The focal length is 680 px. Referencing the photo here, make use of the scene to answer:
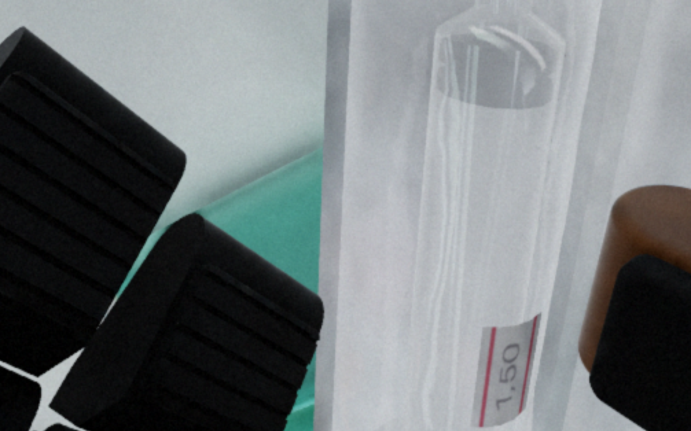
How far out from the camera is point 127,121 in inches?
3.19

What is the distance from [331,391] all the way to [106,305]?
7.4 cm

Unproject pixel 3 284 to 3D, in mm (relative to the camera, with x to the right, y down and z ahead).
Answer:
(-33, 7, 68)

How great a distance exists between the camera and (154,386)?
0.260 feet

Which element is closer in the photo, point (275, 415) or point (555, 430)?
point (275, 415)

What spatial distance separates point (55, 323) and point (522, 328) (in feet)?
0.222

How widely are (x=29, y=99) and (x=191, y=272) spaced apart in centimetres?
2.7

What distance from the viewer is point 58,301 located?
72 millimetres

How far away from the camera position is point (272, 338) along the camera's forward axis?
0.090 m

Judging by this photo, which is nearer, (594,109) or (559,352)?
(594,109)

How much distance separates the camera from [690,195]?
3.24 inches

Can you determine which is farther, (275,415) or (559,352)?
(559,352)

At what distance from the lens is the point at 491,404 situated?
112 mm

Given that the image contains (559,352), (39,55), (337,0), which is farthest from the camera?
(559,352)

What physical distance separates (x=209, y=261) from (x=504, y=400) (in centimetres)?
5.6

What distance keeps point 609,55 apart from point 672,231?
0.045m

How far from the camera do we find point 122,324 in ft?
0.291

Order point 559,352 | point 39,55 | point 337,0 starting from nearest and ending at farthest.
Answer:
point 39,55, point 337,0, point 559,352

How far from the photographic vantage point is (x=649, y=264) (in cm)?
7.3

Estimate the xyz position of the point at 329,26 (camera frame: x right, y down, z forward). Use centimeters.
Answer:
(-0.3, -3.0, 10.9)

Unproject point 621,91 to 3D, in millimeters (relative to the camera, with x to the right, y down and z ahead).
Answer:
(47, -21, 114)

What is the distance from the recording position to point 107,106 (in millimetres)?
80

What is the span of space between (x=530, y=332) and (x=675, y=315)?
3.9 centimetres
